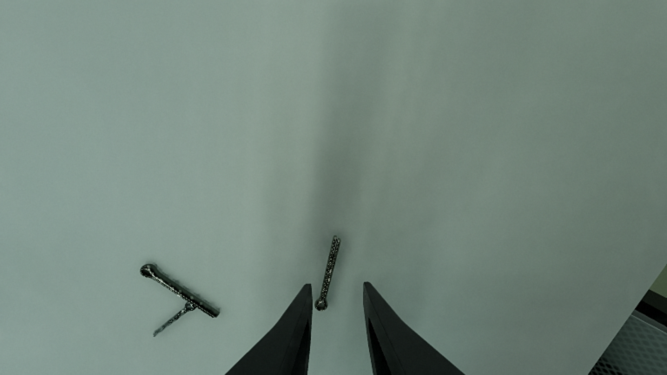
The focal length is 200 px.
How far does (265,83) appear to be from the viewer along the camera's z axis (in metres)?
0.09

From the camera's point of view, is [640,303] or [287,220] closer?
[287,220]

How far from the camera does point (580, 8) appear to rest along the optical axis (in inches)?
3.33

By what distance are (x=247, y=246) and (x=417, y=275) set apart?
4.15 inches

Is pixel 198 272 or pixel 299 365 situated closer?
pixel 299 365

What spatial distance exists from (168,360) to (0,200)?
0.14m

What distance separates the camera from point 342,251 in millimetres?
118

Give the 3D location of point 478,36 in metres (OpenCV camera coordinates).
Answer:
(0.064, -0.067, 0.088)

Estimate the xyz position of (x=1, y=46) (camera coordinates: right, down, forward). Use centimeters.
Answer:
(-14.9, -6.3, 8.9)

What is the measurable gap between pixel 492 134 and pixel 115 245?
218 mm

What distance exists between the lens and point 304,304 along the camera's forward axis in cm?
7.8

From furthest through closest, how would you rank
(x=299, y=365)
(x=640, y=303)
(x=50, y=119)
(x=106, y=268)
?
(x=640, y=303)
(x=106, y=268)
(x=50, y=119)
(x=299, y=365)

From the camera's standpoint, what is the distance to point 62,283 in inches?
4.93

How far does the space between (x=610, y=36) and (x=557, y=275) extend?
128 mm

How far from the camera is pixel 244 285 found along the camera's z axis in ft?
0.41

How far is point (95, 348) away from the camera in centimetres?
14.1

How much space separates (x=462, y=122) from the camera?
3.85 inches
